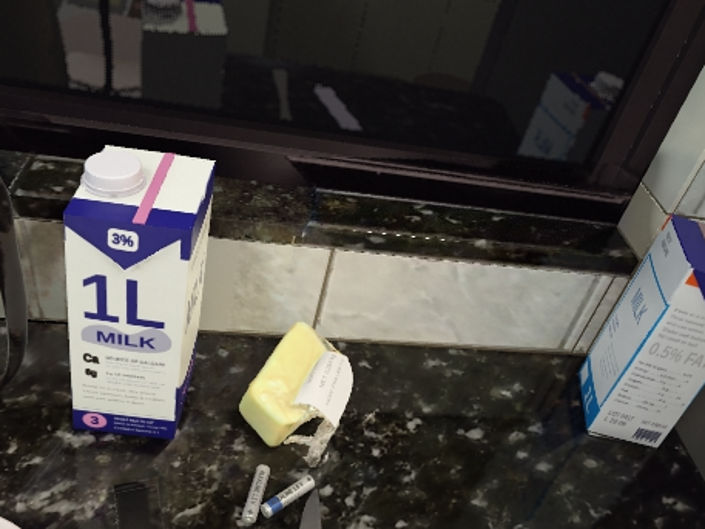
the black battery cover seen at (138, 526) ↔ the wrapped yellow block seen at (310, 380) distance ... 6.1 inches
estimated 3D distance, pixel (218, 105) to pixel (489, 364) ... 13.9 inches
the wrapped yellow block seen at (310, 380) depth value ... 21.3 inches
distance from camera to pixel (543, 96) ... 23.3 inches
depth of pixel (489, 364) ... 26.5 inches
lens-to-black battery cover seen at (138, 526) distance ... 18.9 inches
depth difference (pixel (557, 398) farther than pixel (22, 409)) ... 4.7 inches
